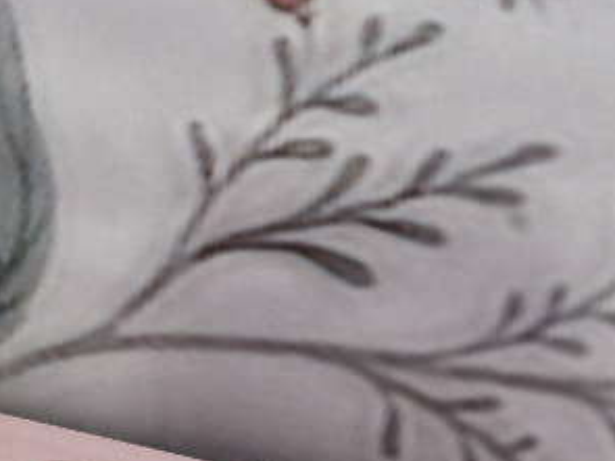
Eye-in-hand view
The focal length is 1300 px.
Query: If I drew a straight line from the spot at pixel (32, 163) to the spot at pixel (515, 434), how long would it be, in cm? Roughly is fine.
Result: 5 centimeters.
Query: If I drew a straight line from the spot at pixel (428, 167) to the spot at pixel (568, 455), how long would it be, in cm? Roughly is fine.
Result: 3 centimeters.
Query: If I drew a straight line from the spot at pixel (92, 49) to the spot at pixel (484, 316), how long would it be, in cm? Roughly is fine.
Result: 4 centimeters.
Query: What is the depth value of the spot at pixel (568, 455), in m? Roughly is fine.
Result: 0.12 meters.
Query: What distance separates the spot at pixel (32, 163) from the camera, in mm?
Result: 111 millimeters.
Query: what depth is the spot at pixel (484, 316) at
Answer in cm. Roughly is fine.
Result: 12 centimeters.
